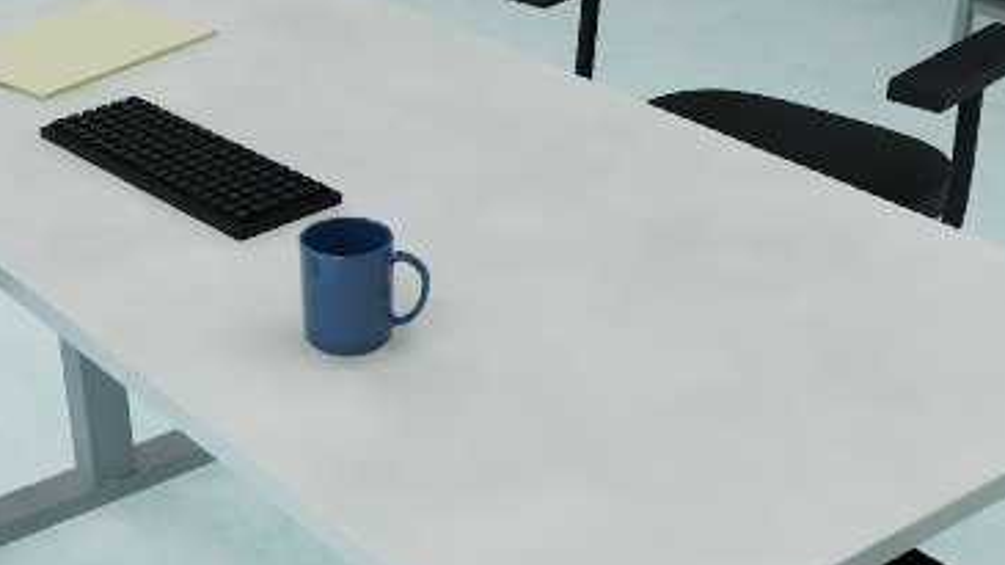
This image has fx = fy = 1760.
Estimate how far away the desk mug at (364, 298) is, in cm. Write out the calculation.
Real size ≈ 11.9 cm
Edges: (361, 218), (367, 355)
Apparent size = sqrt((367 - 361)^2 + (355 - 218)^2) = 137 px
Depth = focal length * real size / apparent size = 1760 * 11.9 / 137 = 152.9 cm
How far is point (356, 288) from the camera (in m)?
1.453
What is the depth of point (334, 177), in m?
1.804
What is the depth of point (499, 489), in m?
1.320
